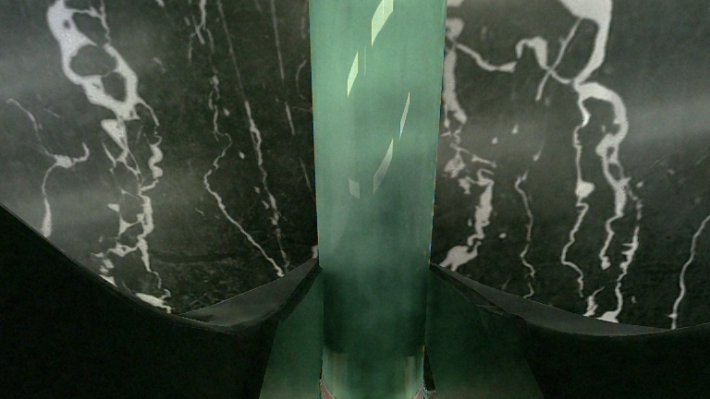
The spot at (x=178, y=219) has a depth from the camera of 150 millimeters.
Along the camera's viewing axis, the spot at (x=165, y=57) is 127 millimeters out.
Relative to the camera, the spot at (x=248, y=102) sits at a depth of 132 millimeters.
